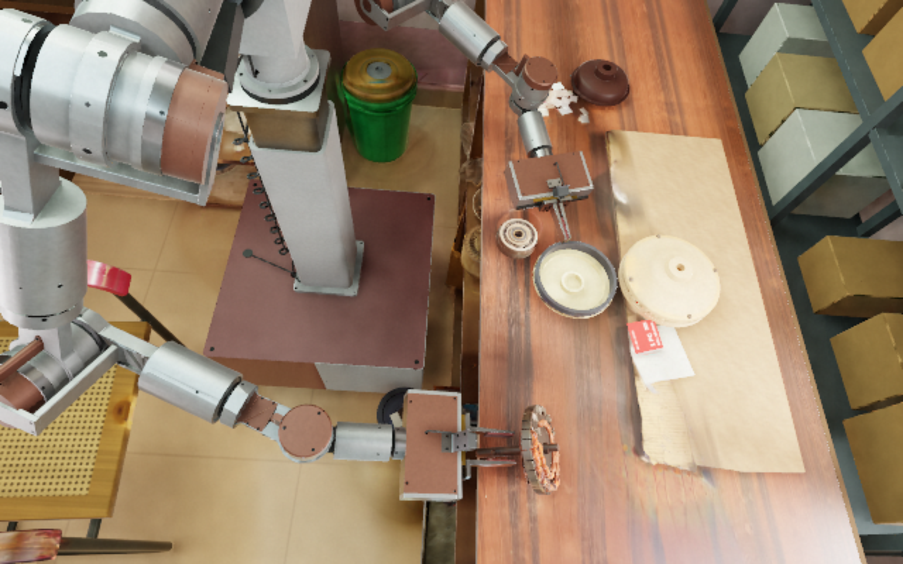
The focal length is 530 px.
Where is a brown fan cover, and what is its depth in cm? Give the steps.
Pixel: (611, 83)
Endpoints: (581, 63), (620, 102)
Span in pixels = sqrt((620 - 581)^2 + (102 - 63)^2) = 55 px
True span ≈ 13.3 cm
Depth = focal length * true span / span in pixels = 530 * 13.3 / 55 = 128.2 cm
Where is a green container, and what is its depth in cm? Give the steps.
Pixel: (380, 66)
Endpoints: (343, 75), (416, 75)
Span in pixels = 416 - 343 = 73 px
True span ≈ 24.9 cm
Depth = focal length * true span / span in pixels = 530 * 24.9 / 73 = 180.8 cm
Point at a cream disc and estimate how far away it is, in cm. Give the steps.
Pixel: (683, 271)
Endpoints: (633, 245), (705, 317)
Span in pixels = sqrt((705 - 633)^2 + (317 - 245)^2) = 102 px
True span ≈ 18.1 cm
Depth = focal length * true span / span in pixels = 530 * 18.1 / 102 = 94.0 cm
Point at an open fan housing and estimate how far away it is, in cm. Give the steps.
Pixel: (572, 267)
Endpoints: (533, 279), (616, 279)
Span in pixels = 616 - 533 = 83 px
True span ≈ 15.7 cm
Depth = focal length * true span / span in pixels = 530 * 15.7 / 83 = 100.3 cm
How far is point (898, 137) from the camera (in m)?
1.13
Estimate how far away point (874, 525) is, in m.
1.15
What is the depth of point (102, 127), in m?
0.40
